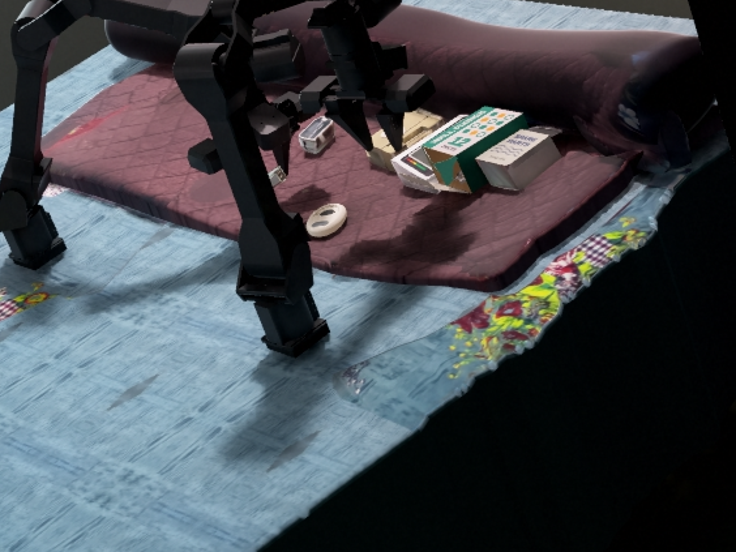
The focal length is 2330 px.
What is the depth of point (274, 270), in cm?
288.2
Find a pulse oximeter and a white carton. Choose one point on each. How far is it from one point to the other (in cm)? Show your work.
Pulse oximeter: at (309, 144), depth: about 339.1 cm
White carton: at (523, 158), depth: about 306.4 cm
Offset across the image: about 28.4 cm
Depth offset = 339.1 - 306.4 = 32.7 cm
Distance = sqrt(offset across the image^2 + depth offset^2) = sqrt(28.4^2 + 32.7^2) = 43.3 cm
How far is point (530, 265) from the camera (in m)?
2.92
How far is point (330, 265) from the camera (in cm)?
310.9
